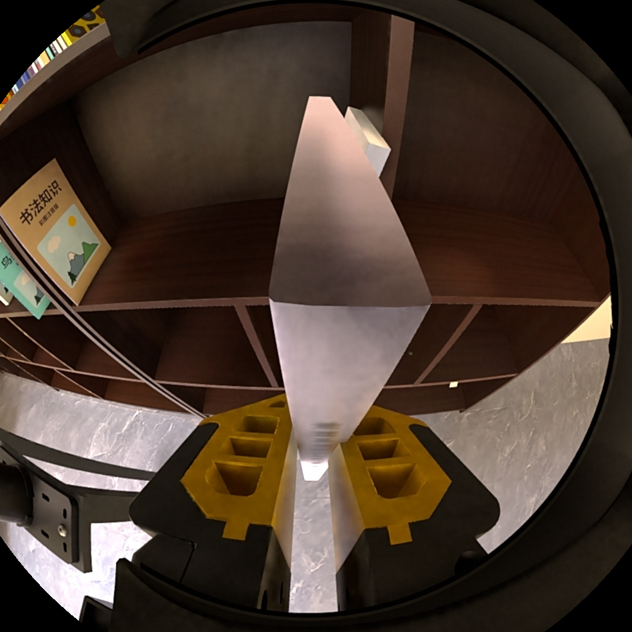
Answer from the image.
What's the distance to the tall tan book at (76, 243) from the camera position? 37.3 centimeters
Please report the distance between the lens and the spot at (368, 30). 15.9 centimeters
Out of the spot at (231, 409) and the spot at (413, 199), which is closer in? the spot at (413, 199)
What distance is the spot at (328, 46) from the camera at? 27.0 centimeters
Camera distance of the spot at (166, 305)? 38.9 centimeters
